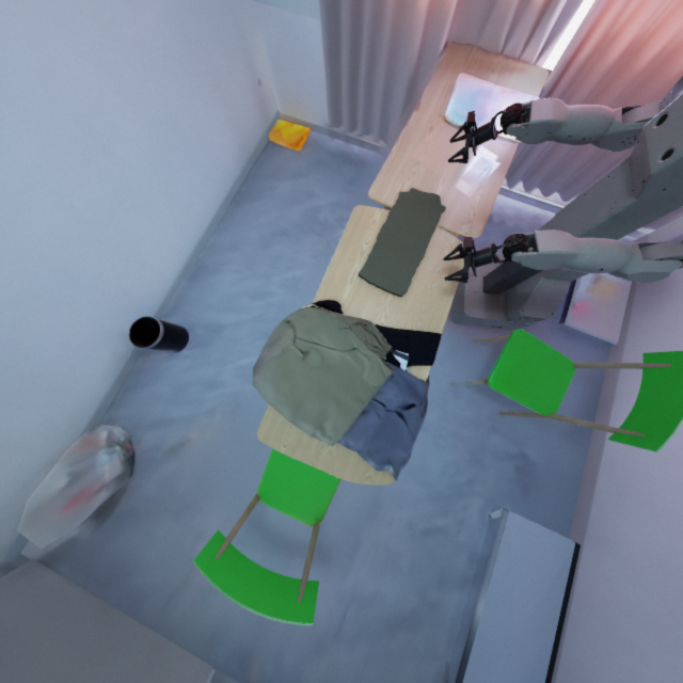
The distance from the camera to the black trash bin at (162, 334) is 146.8 centimeters.
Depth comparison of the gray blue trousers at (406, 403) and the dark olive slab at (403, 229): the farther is the dark olive slab.
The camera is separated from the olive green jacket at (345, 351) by 83.3 centimeters.
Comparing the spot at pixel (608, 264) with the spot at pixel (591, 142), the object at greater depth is the spot at pixel (591, 142).
